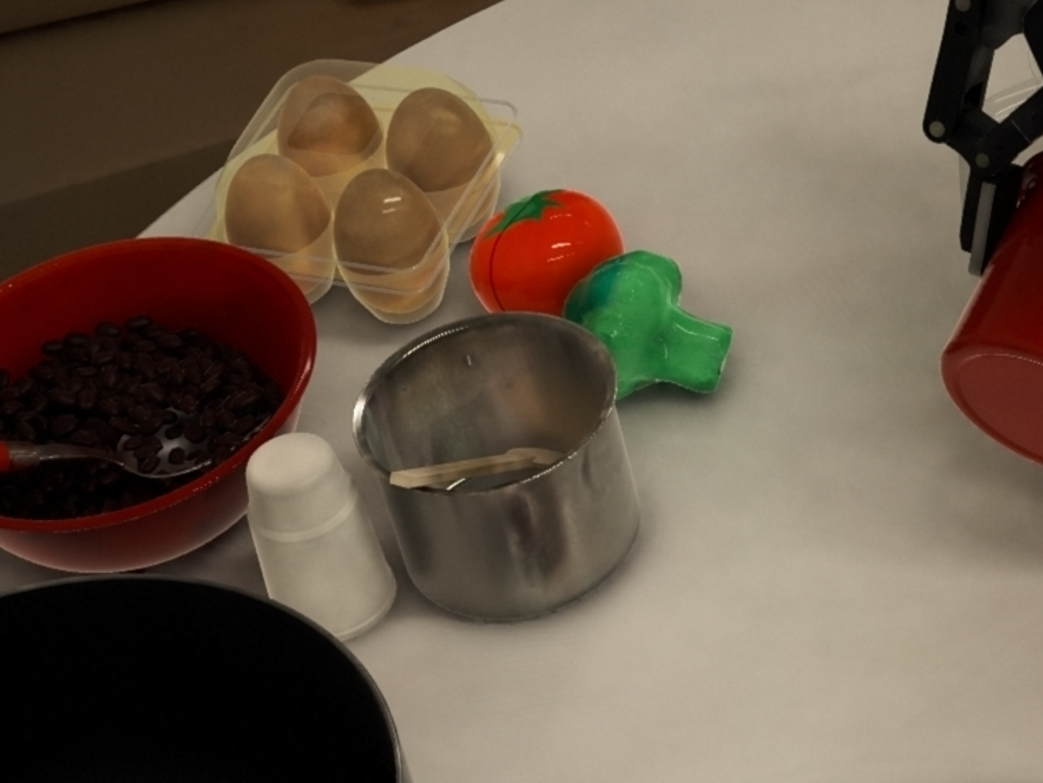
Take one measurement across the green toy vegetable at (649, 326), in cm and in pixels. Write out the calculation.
Physical size ≈ 5.7 cm
Endpoints: (607, 260), (690, 390)
Apparent size = √((690 − 607)² + (390 − 260)²) = 154 px
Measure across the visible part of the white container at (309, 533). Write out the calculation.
Physical size ≈ 7.9 cm
Endpoints: (271, 440), (352, 637)
Apparent size = √((352 − 271)² + (637 − 440)²) = 213 px
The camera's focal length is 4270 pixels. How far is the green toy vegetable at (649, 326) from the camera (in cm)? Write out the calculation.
Distance from the camera = focal length × physical size / apparent size = 4270 × 5.7 / 154 = 158.0 cm
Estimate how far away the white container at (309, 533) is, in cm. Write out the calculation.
Distance from the camera = focal length × physical size / apparent size = 4270 × 7.9 / 213 = 158.4 cm
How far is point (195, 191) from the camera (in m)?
1.752
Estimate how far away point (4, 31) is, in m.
2.209
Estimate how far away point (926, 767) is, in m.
1.438
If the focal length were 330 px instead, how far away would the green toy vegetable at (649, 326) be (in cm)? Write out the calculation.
Distance from the camera = focal length × physical size / apparent size = 330 × 5.7 / 154 = 12.2 cm
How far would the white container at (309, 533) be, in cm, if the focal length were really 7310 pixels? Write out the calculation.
Distance from the camera = focal length × physical size / apparent size = 7310 × 7.9 / 213 = 271.1 cm
